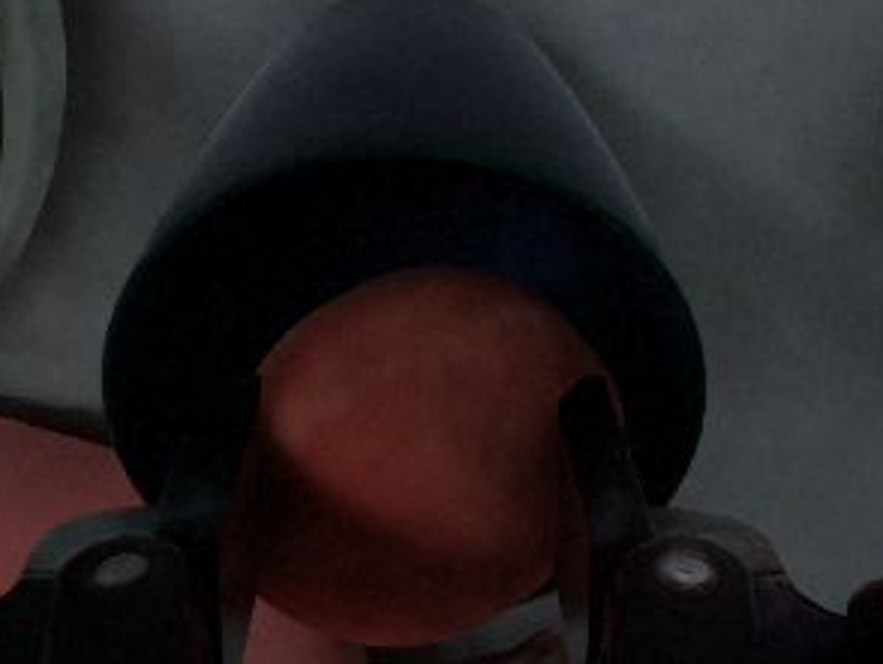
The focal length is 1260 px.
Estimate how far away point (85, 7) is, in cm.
22.1
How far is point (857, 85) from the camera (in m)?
0.23
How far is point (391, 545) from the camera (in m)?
0.14
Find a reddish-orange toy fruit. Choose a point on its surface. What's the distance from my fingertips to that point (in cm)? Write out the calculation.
Where the fingertips would meet: pixel (406, 447), depth ≈ 15.7 cm
Reddish-orange toy fruit: pixel (385, 482), depth ≈ 13.8 cm
Ahead = object depth - fingertip depth = 13.8 - 15.7 = -1.9 cm
Right of the fingertips ≈ -0.2 cm
Down from the fingertips ≈ 0.0 cm
Distance = √(ahead² + right² + down²) = √((-1.9)² + (-0.2)² + 0.0²) = 1.9 cm
